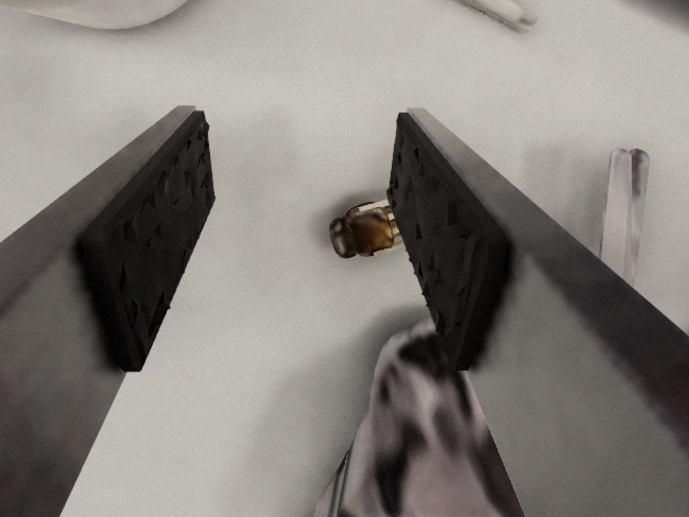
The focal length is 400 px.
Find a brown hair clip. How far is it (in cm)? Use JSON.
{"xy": [356, 228], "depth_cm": 13.5}
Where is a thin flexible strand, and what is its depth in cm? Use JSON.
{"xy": [493, 6], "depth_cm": 13.4}
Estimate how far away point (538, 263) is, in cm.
3.9
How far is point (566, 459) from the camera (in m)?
0.034
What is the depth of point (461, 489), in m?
0.097
